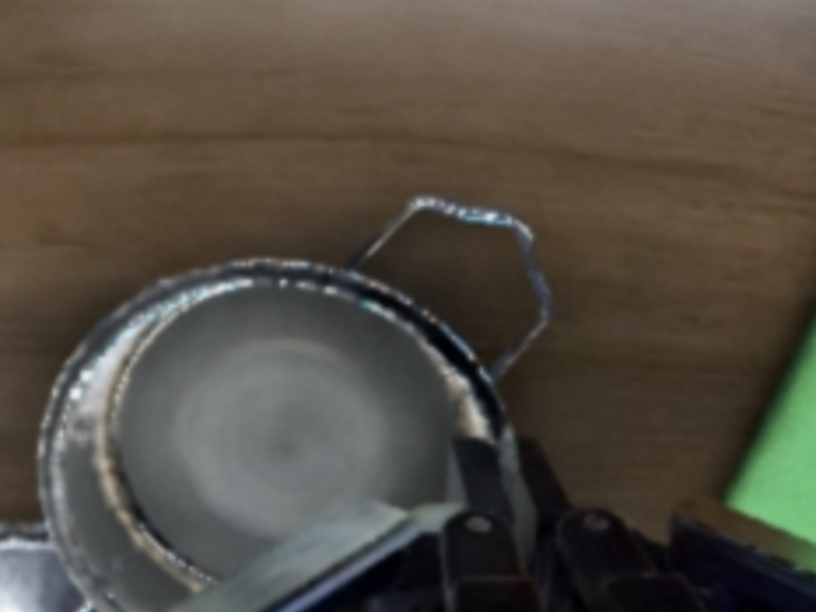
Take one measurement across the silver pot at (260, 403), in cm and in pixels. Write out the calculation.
Real span ≈ 10.8 cm
Edge pixels: (38, 494), (546, 324)
Apparent span = √((546 − 38)² + (494 − 324)²) = 536 px
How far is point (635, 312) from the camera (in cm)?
17.0
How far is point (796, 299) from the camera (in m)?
0.168
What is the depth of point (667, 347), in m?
0.173
